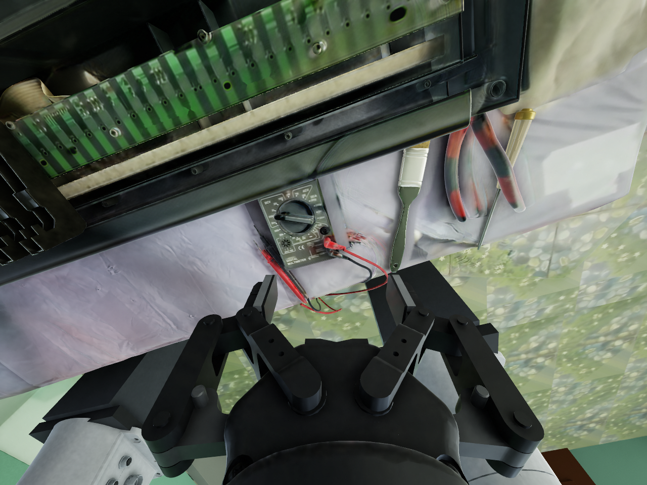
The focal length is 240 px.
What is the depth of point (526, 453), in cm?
8.0
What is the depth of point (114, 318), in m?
0.321
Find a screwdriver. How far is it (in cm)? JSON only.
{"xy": [526, 117], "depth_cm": 21.1}
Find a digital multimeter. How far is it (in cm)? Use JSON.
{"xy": [290, 227], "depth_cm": 25.0}
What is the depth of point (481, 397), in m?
0.090
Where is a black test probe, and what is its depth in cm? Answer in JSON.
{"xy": [264, 240], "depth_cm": 26.9}
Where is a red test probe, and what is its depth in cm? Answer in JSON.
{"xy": [288, 281], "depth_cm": 29.5}
